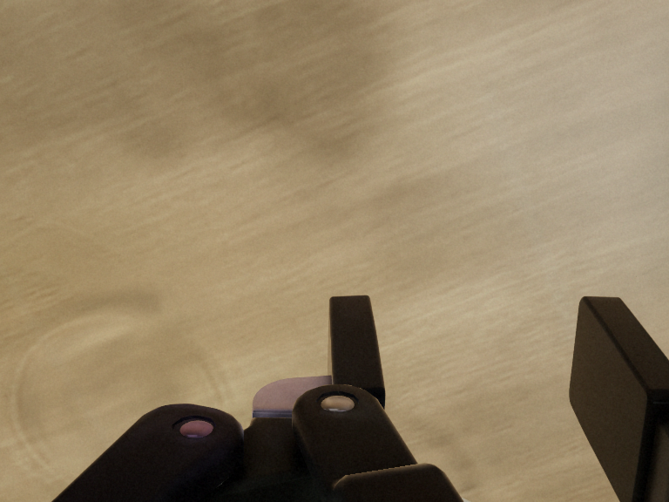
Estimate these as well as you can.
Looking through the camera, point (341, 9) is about 246 mm away.
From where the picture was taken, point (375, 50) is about 250 mm away.
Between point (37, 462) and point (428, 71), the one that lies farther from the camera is point (37, 462).
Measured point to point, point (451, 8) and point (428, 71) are 17 mm apart.
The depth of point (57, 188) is 261 mm.
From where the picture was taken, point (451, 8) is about 246 mm away.
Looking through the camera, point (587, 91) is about 255 mm away.
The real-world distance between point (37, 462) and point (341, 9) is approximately 163 mm.
